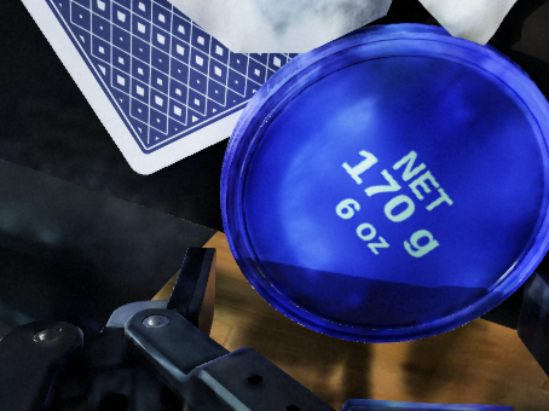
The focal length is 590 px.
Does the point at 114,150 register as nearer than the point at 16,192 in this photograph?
Yes

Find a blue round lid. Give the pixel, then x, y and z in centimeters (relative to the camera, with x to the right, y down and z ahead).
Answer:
(341, 146), at (1.6, -1.4, 13.9)

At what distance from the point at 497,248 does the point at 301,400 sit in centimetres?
8.5

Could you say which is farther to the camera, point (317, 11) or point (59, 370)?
point (317, 11)

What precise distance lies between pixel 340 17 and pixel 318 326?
0.273 feet

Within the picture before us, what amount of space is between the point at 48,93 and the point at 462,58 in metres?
0.097

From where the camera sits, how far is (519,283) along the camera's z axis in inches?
6.08

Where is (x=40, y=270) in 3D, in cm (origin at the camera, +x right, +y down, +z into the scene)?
(-20.3, 5.6, 51.5)

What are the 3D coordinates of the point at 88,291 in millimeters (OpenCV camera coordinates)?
(-164, 76, 526)

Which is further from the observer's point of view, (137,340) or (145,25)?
(145,25)

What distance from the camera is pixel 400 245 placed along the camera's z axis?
15.1 cm

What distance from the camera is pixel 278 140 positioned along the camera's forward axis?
0.138 meters

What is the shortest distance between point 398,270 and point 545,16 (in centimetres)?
7.1

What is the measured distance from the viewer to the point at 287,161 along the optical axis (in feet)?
0.461

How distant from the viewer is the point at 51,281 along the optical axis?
52.0 cm

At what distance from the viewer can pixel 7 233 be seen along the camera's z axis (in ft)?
1.636

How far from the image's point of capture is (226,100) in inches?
5.52

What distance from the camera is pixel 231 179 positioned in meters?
0.143
